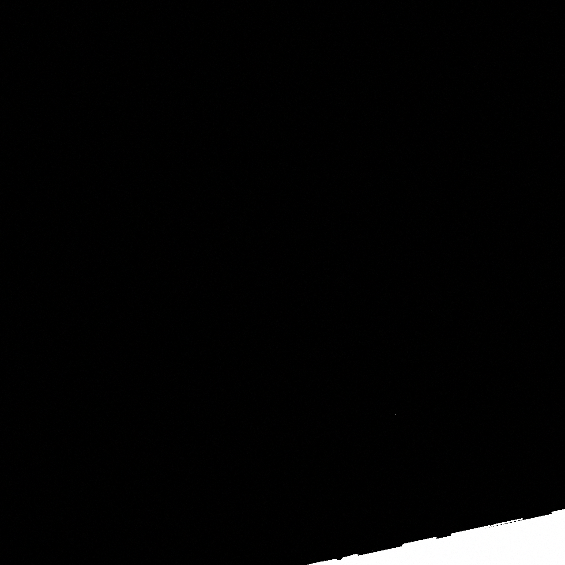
From where this photo was taken, how far away is point (275, 401) (cm)? Just the number.
Answer:
378
Let me know the depth of point (145, 80). (Unit: cm) Just the number.
Answer:
338
Looking at this photo, what's the depth of point (478, 501) (cm)? Just the number.
Answer:
411
How far back from the lens is point (193, 403) (cm)? Just the number.
Answer:
371
